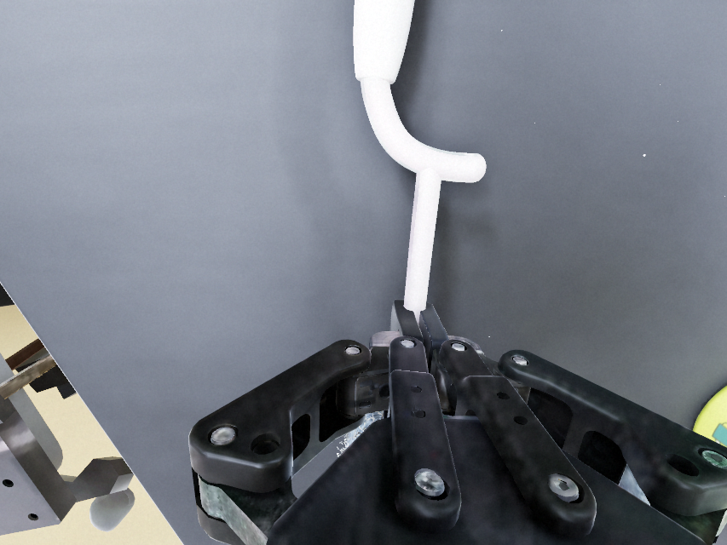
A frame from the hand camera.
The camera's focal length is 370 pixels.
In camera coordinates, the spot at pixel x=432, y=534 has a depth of 6.5 cm.
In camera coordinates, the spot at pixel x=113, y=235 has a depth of 17.2 cm.
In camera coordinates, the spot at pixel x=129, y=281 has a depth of 18.0 cm.
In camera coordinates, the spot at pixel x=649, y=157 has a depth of 17.5 cm.
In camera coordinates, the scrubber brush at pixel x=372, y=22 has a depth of 12.6 cm.
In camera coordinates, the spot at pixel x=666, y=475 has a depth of 8.1 cm.
